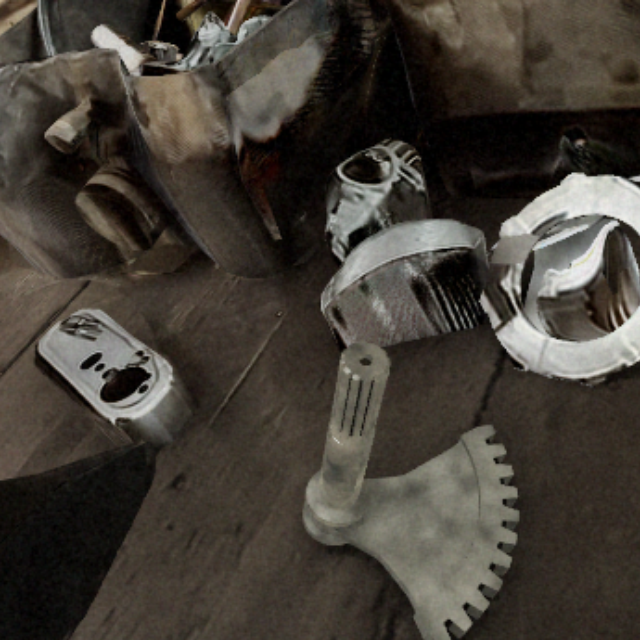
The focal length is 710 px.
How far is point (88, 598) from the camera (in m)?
0.103
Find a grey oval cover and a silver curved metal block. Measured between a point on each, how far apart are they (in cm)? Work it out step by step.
Grey oval cover: pixel (101, 349), depth ≈ 43.1 cm
Silver curved metal block: pixel (401, 262), depth ≈ 36.5 cm
Offset in the image plane ≈ 18.5 cm
Depth offset = 43.1 - 36.5 = 6.6 cm
Straight-line distance = sqrt(offset in the image plane^2 + depth offset^2) = sqrt(18.5^2 + 6.6^2) = 19.6 cm
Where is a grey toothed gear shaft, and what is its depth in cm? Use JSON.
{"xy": [418, 529], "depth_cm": 29.8}
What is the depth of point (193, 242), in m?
0.533
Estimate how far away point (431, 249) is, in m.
0.364
